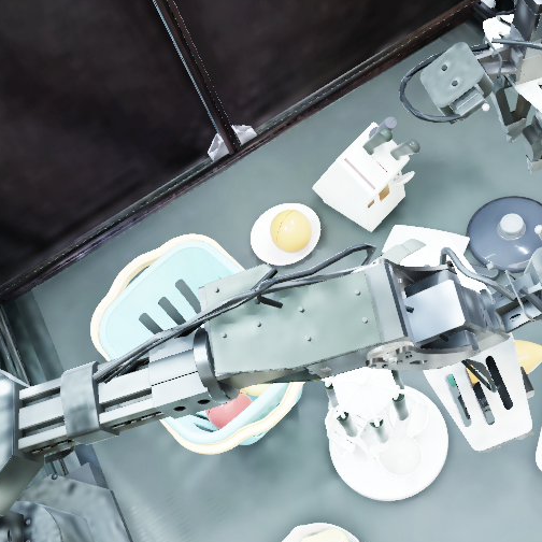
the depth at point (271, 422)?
71.9 centimeters
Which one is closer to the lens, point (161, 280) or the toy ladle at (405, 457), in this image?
The toy ladle at (405, 457)
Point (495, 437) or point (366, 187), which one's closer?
Point (495, 437)
